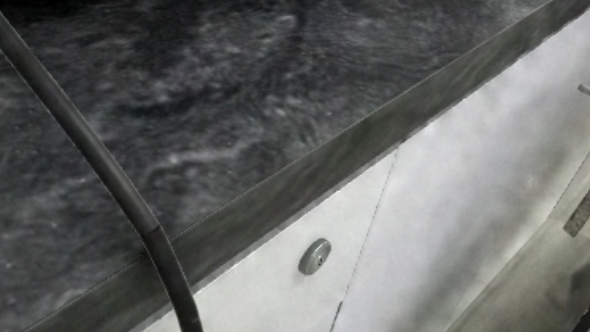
Question: How far does the spot at pixel (x=489, y=46) lie from the point of view of this shot?
Answer: In camera coordinates, the spot at pixel (x=489, y=46) has a depth of 38.2 centimeters.

Question: How far does the spot at pixel (x=470, y=38) lie from the point of view of this shot?
Answer: In camera coordinates, the spot at pixel (x=470, y=38) has a depth of 37.3 centimeters.

Question: How far does the spot at pixel (x=436, y=138) lie from the point of view of this shot?
Answer: In camera coordinates, the spot at pixel (x=436, y=138) has a depth of 42.7 centimeters.

Question: How far does the spot at pixel (x=438, y=99) lie from the point of view of this shot?
Answer: In camera coordinates, the spot at pixel (x=438, y=99) has a depth of 36.4 centimeters.

Question: How far does the spot at pixel (x=192, y=245) lie from the point of view of this shot?
Answer: In camera coordinates, the spot at pixel (x=192, y=245) has a depth of 23.5 centimeters.

Question: How far does the spot at pixel (x=473, y=37) lie from the point of view of this shot?
Answer: In camera coordinates, the spot at pixel (x=473, y=37) has a depth of 37.5 centimeters.

